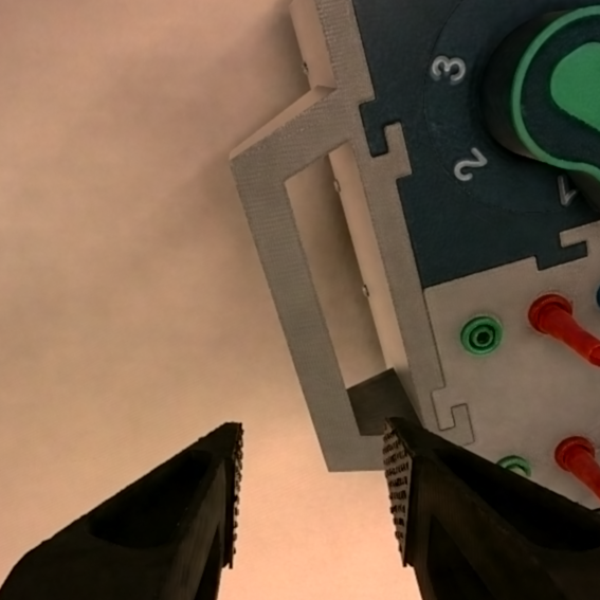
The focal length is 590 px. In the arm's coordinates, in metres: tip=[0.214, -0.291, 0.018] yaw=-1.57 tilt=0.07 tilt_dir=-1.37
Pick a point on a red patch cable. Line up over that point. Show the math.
Red patch cable: at (598, 351)
Where the gripper would land: (290, 329)
Offset right in the image: about 0.083 m
Offset up in the image: about 0.006 m (measured in the arm's xy plane; from this camera angle, the point appears below the landing spot)
Image right, in the arm's axes = (cos(yaw), sin(yaw)) = (cos(-1.57), sin(-1.57)) = (0.001, -1.000)
Image up, in the arm's axes = (-sin(yaw), cos(yaw)) = (1.000, 0.001)
Move = offset right * image right + offset up * image up = 0.083 * (0.001, -1.000) + 0.006 * (1.000, 0.001) = (0.006, -0.083) m
Goal = tip + move = (0.214, -0.291) + (0.006, -0.083) = (0.220, -0.374) m
Length of the move = sqrt(0.006^2 + (-0.083)^2) = 0.083 m
Already lined up (within 0.02 m)? 0.083 >= 0.02, so no
